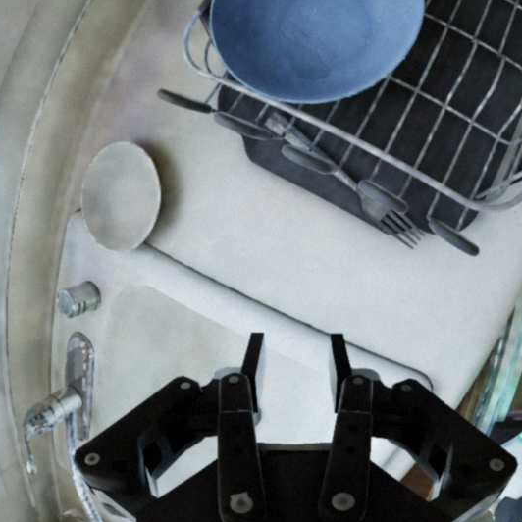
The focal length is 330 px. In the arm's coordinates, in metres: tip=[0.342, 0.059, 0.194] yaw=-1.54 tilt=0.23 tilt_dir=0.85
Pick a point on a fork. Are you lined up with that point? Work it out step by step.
Fork: pixel (371, 208)
Where the gripper would land: (329, 279)
Error right in the image ≈ 0.043 m
Error up in the image ≈ 0.077 m
Image right, in the arm's axes = (cos(yaw), sin(yaw)) = (cos(-1.54), sin(-1.54)) = (0.031, -1.000)
Image up, in the arm's axes = (-sin(yaw), cos(yaw)) = (1.000, 0.031)
Move = error right × image right + error up × image up = 0.043 × (0.031, -1.000) + 0.077 × (1.000, 0.031) = (0.078, -0.041) m
Target = tip + move = (0.342, 0.059) + (0.078, -0.041) = (0.420, 0.018) m
Length of the move = √(0.078² + (-0.041)²) = 0.088 m
Lined up (within 0.02 m)? 0.088 ≥ 0.02, so no
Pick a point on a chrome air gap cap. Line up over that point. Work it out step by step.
Chrome air gap cap: pixel (87, 302)
Where the gripper would land: (329, 279)
Error right in the image ≈ -0.323 m
Error up in the image ≈ -0.046 m
Image right, in the arm's axes = (cos(yaw), sin(yaw)) = (cos(-1.54), sin(-1.54)) = (0.031, -1.000)
Image up, in the arm's axes = (-sin(yaw), cos(yaw)) = (1.000, 0.031)
Move = error right × image right + error up × image up = -0.323 × (0.031, -1.000) + (-0.046) × (1.000, 0.031) = (-0.056, 0.322) m
Target = tip + move = (0.342, 0.059) + (-0.056, 0.322) = (0.286, 0.381) m
Length of the move = √((-0.056)² + 0.322²) = 0.327 m
Lined up before moving (within 0.02 m)? 0.327 ≥ 0.02, so no
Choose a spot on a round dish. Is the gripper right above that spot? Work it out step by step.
Round dish: pixel (111, 195)
Where the gripper would land: (329, 279)
Error right in the image ≈ -0.291 m
Error up in the image ≈ 0.099 m
Image right, in the arm's axes = (cos(yaw), sin(yaw)) = (cos(-1.54), sin(-1.54)) = (0.031, -1.000)
Image up, in the arm's axes = (-sin(yaw), cos(yaw)) = (1.000, 0.031)
Move = error right × image right + error up × image up = -0.291 × (0.031, -1.000) + 0.099 × (1.000, 0.031) = (0.090, 0.294) m
Target = tip + move = (0.342, 0.059) + (0.090, 0.294) = (0.432, 0.353) m
Length of the move = √(0.090² + 0.294²) = 0.307 m
Lined up (within 0.02 m)? 0.307 ≥ 0.02, so no
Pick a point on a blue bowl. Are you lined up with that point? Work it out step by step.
Blue bowl: pixel (294, 4)
Where the gripper would land: (329, 279)
Error right in the image ≈ -0.024 m
Error up in the image ≈ 0.274 m
Image right, in the arm's axes = (cos(yaw), sin(yaw)) = (cos(-1.54), sin(-1.54)) = (0.031, -1.000)
Image up, in the arm's axes = (-sin(yaw), cos(yaw)) = (1.000, 0.031)
Move = error right × image right + error up × image up = -0.024 × (0.031, -1.000) + 0.274 × (1.000, 0.031) = (0.273, 0.032) m
Target = tip + move = (0.342, 0.059) + (0.273, 0.032) = (0.615, 0.091) m
Length of the move = √(0.273² + 0.032²) = 0.275 m
Lined up (within 0.02 m)? 0.275 ≥ 0.02, so no
